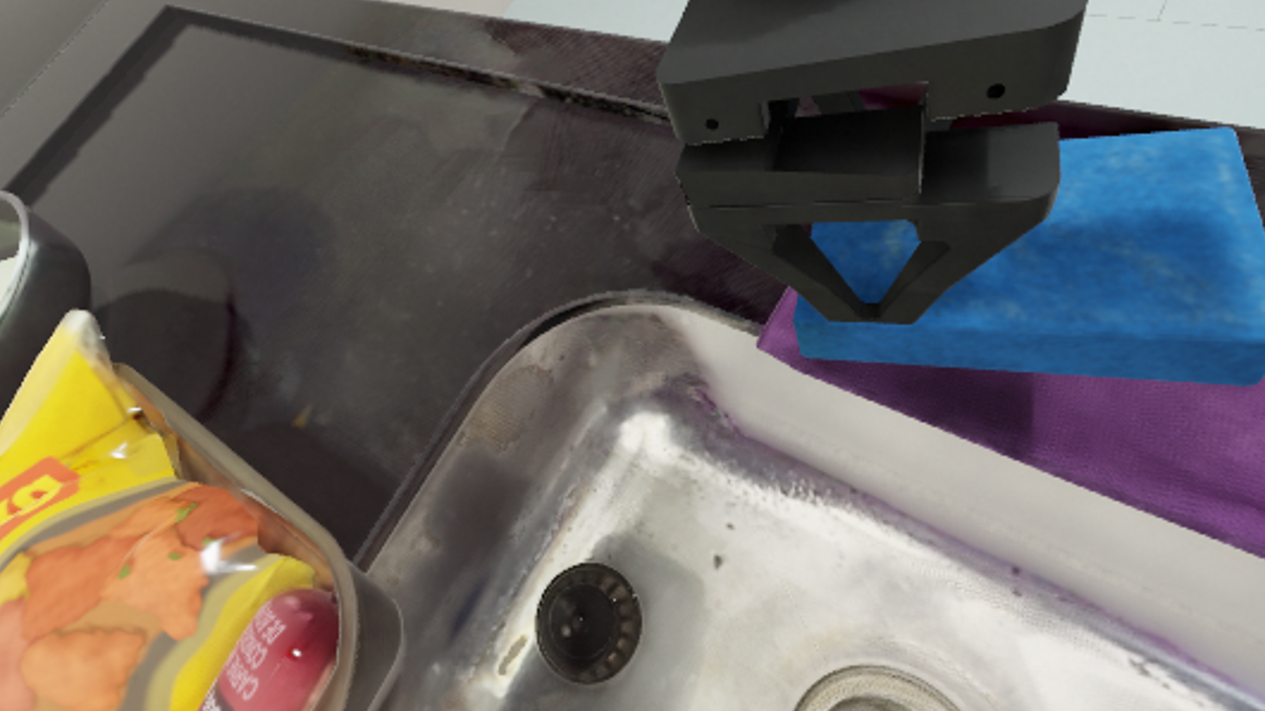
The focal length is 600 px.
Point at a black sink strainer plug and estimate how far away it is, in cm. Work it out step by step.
Location: (588, 645)
Edge pixels: (535, 623), (641, 623)
Apparent size = 641 − 535 = 106 px
Actual size ≈ 8.0 cm
Distance from the camera = focal length × actual size / apparent size = 600 × 8.0 / 106 = 45.3 cm
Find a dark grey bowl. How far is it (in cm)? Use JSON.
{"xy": [8, 356], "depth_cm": 39.0}
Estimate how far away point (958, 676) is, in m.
0.367
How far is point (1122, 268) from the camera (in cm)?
15.1
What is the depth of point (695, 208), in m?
0.127
